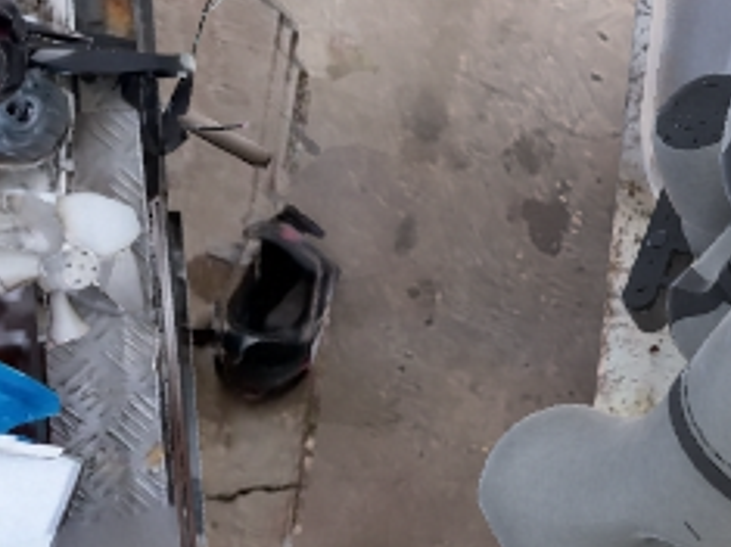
(1) In this image, is the white fan blade at (104, 250) over 3 meters away from the camera?
A. Yes B. No
Solution: B
(2) In this image, is the spot at pixel (91, 312) over 1.4 meters away from the camera?
A. Yes B. No
Solution: A
(3) In this image, is the spot at pixel (726, 340) over 3 meters away from the camera?
A. Yes B. No
Solution: B
(4) In this image, is the spot at pixel (685, 181) over 4 meters away from the camera?
A. No B. Yes
Solution: A
(5) In this image, is the spot at pixel (720, 82) over 1.5 meters away from the camera?
A. Yes B. No
Solution: A
(6) In this image, is the spot at pixel (66, 402) over 3 meters away from the camera?
A. No B. Yes
Solution: A
